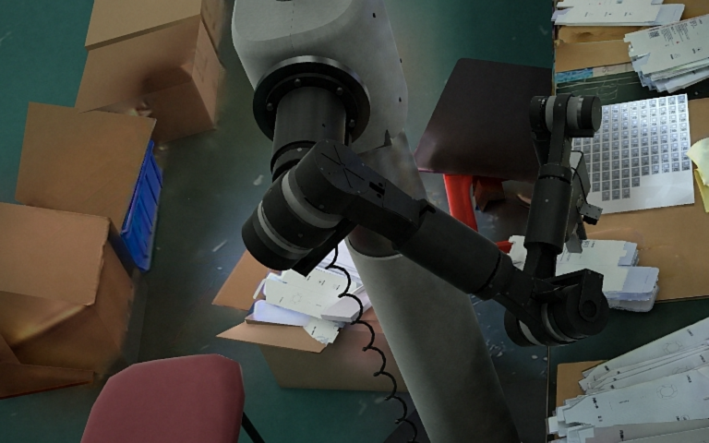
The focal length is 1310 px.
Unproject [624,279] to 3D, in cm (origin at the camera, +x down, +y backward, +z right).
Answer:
(9.7, -218.5, 45.2)

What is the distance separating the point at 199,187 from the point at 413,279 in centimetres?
177.0

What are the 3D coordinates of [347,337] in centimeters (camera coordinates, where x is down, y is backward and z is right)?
(27.1, -305.1, -1.6)

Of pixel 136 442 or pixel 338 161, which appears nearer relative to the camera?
pixel 338 161

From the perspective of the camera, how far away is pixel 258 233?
70.05 inches

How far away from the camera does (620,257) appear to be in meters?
2.230

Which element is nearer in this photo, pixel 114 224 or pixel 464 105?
pixel 464 105

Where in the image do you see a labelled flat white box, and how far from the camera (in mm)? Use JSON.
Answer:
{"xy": [671, 40], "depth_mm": 2573}

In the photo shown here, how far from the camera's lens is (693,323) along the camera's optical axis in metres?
2.119

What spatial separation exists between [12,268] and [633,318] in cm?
187.9

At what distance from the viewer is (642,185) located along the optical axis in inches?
93.48

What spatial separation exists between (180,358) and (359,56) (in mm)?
1105

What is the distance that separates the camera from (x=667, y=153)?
2.415m

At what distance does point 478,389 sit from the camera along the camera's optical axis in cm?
256.0

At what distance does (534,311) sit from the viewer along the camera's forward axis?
1.832 meters

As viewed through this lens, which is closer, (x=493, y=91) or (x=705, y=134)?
(x=705, y=134)

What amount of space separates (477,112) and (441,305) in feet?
2.845

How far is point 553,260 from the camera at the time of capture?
1.948 m
